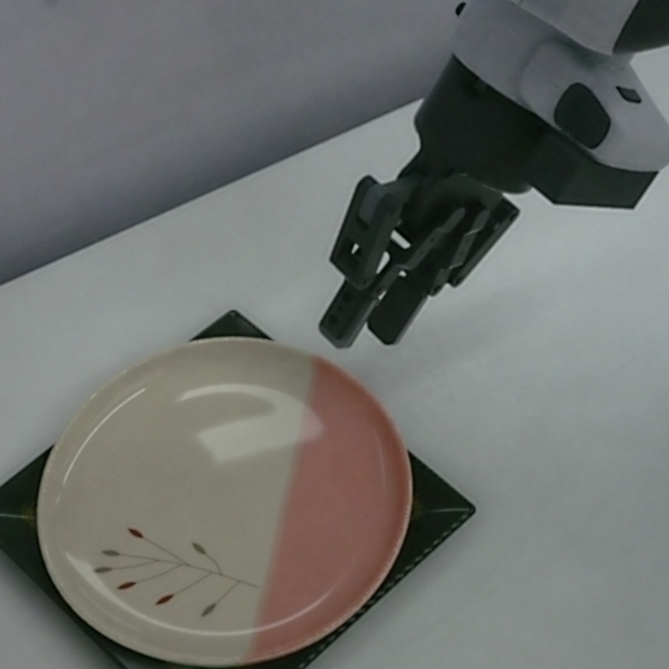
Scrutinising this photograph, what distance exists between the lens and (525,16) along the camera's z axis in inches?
31.02

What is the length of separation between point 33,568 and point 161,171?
1.051 ft

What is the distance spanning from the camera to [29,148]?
1.013 metres

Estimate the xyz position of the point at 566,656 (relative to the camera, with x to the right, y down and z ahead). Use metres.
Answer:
(0.128, 0.178, 0.875)

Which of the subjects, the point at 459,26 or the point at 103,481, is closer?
the point at 459,26

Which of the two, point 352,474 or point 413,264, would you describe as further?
point 352,474

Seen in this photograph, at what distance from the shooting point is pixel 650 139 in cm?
78.9

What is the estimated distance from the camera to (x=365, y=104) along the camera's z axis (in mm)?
1151

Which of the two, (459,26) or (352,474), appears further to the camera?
(352,474)

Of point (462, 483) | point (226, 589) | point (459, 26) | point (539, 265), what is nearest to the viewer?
point (459, 26)

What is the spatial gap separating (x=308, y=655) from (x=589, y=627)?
0.161 metres

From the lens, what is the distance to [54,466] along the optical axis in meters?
0.916

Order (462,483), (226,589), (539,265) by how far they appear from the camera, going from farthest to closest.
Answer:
(539,265) > (462,483) > (226,589)

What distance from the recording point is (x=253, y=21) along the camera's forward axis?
103.4 centimetres

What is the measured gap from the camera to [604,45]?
71.2 centimetres

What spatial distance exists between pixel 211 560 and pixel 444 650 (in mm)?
139

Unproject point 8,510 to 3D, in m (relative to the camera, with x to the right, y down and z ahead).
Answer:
(-0.187, 0.101, 0.913)

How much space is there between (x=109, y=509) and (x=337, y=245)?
20.6 cm

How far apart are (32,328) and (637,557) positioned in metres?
0.406

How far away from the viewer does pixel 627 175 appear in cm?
81.8

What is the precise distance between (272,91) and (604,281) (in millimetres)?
262

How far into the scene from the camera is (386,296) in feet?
3.020

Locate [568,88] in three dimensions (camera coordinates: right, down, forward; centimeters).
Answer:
(11.6, -12.1, 78.4)
